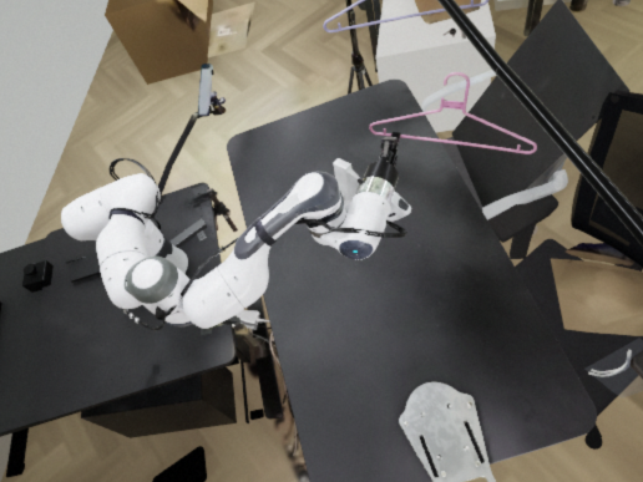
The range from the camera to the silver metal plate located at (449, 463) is 1.23 m.
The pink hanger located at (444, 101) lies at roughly 1.16 m from the camera.
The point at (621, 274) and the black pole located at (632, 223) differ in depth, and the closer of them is the black pole located at (632, 223).
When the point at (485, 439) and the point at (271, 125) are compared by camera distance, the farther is the point at (271, 125).
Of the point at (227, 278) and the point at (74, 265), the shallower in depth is the point at (227, 278).
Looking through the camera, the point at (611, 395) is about 1.56 m away.
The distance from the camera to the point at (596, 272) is 1.72 m.
